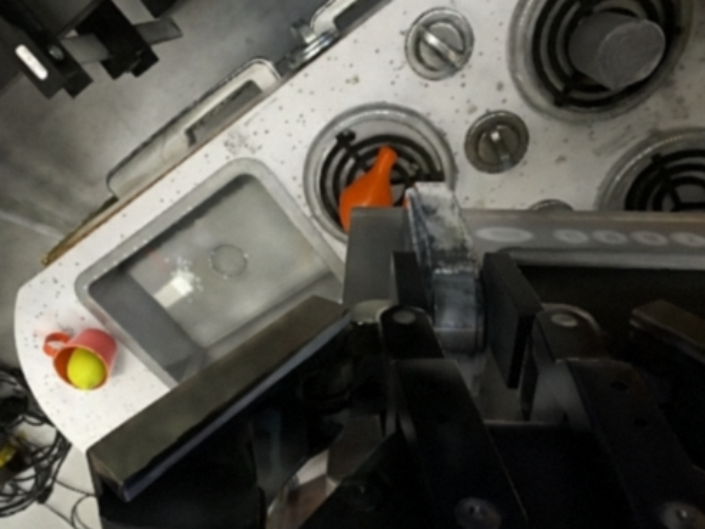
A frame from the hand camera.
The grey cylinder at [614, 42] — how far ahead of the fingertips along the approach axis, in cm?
26.9 centimetres
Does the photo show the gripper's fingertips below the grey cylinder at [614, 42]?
yes
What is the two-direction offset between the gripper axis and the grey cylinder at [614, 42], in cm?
right by 14.3 centimetres; up by 4.1 centimetres
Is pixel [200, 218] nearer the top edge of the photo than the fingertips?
yes
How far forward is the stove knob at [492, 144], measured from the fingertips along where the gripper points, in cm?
33.9 centimetres
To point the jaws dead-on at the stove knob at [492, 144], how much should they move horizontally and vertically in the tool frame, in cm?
right by 9.0 centimetres; down by 4.4 centimetres
